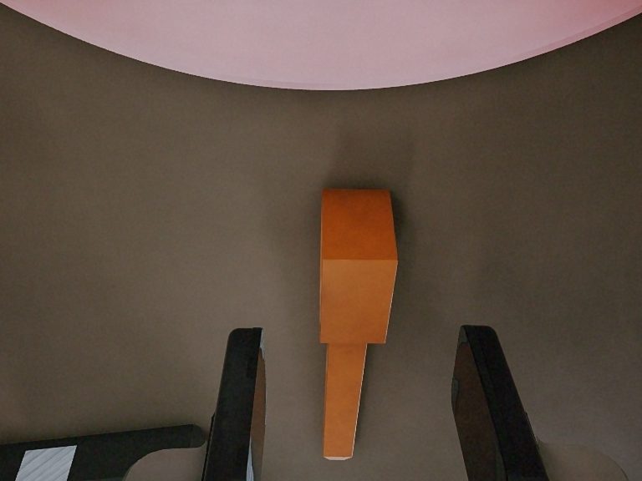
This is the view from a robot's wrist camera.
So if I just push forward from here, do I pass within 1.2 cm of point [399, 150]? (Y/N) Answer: N
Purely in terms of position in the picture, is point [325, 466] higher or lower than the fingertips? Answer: lower
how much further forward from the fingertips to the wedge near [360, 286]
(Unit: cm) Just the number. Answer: 2.9
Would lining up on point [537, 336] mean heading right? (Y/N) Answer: Y
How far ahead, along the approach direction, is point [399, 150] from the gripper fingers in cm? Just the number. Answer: 4.9
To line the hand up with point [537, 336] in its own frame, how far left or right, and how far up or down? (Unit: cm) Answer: 6.6 to the right, 5.2 down
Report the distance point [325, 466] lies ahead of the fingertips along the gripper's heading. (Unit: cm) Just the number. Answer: 9.4
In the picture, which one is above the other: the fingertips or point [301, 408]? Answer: the fingertips
